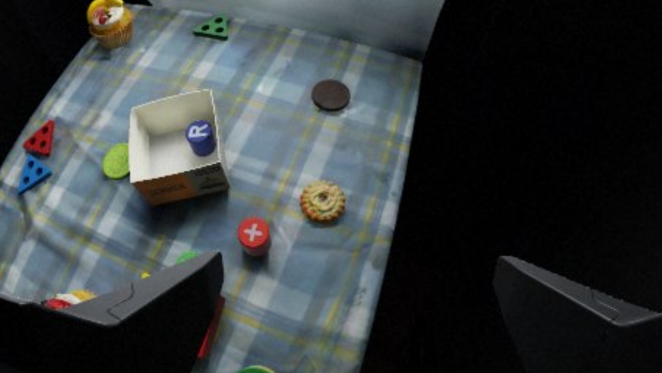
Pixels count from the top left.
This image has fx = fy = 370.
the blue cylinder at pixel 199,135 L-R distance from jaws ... Left 14 centimetres
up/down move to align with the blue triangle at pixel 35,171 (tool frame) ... Down 3 centimetres
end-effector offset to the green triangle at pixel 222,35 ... Left 16 centimetres, up 12 centimetres, forward 39 centimetres
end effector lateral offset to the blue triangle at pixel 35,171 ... Left 37 centimetres
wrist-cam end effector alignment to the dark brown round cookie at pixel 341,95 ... Left 0 centimetres, up 4 centimetres
